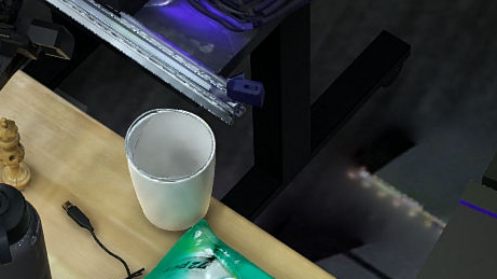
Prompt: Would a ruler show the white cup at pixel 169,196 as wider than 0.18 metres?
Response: Nope.

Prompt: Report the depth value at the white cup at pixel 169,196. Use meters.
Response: 2.4 metres.

